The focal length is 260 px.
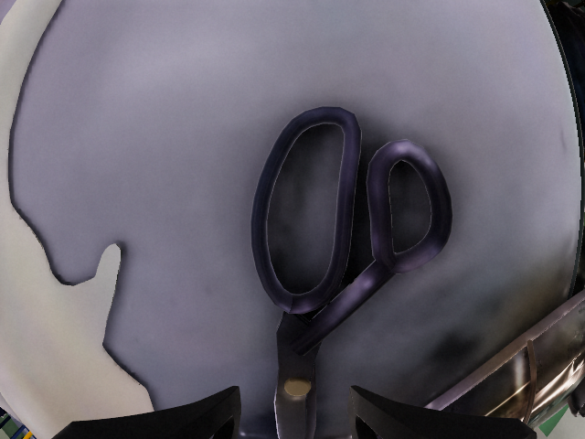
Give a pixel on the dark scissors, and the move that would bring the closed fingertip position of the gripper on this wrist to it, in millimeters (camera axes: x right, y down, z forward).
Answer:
[296, 344], offset (1, -25, 7)

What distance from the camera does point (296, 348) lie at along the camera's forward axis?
0.320 feet

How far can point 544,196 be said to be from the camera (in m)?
0.098

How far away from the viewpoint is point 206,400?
6.5 centimetres

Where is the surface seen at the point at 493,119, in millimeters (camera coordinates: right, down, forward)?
(97, -48, 92)

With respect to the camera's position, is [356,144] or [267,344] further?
[267,344]

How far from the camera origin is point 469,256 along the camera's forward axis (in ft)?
0.338

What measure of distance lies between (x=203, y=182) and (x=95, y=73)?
0.286 feet

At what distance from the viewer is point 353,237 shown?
0.102m

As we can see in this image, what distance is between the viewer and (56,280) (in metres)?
0.104

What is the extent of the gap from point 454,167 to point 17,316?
304mm

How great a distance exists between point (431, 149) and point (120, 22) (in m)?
0.164

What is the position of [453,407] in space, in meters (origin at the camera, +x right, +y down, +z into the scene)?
(0.096, 0.112, 0.104)

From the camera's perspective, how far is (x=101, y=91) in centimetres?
9.1

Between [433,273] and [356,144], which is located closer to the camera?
[356,144]

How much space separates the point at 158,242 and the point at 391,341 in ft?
0.385

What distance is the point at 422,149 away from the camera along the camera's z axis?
8.4 centimetres
